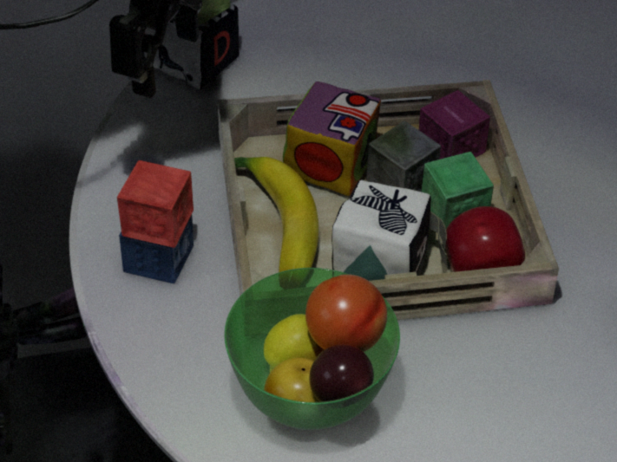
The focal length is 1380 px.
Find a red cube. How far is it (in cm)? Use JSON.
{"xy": [153, 187], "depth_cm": 129.0}
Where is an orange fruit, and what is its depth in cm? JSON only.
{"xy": [363, 310], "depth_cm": 118.5}
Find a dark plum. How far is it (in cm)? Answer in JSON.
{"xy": [331, 367], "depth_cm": 114.7}
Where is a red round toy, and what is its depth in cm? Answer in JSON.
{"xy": [481, 240], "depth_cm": 130.3}
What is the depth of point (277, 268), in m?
1.35
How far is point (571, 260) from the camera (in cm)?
138.5
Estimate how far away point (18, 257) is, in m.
2.40
